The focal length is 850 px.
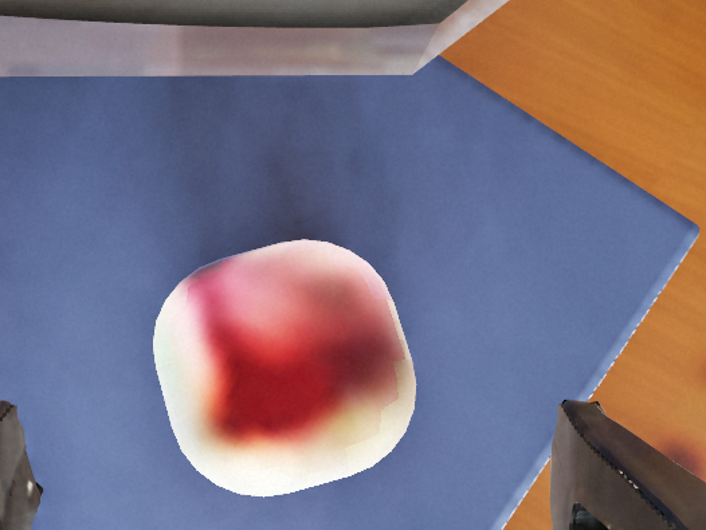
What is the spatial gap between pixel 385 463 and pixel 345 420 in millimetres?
55

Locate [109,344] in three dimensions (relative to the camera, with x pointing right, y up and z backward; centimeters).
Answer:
(-4.9, -1.6, -17.0)

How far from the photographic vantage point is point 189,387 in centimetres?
11.7

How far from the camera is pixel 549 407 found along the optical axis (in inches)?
6.66

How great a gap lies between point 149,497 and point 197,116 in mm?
80

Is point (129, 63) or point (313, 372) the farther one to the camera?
point (313, 372)

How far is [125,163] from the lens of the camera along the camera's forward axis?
7.09 inches

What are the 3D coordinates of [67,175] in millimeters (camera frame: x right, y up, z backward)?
(-59, 18, -179)

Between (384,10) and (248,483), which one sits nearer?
(384,10)

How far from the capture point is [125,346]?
170mm

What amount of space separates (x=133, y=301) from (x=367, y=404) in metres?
0.075

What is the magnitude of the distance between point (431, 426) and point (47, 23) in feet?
0.515

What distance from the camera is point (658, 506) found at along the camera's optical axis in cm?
8.0

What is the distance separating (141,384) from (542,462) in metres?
0.082

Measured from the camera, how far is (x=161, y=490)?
0.536 ft

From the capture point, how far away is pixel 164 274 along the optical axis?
0.174 m

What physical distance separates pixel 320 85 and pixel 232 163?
2.5cm

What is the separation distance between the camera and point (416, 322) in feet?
0.567

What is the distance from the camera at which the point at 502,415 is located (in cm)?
16.9

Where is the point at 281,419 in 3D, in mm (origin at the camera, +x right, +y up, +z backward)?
(-10, -21, -113)
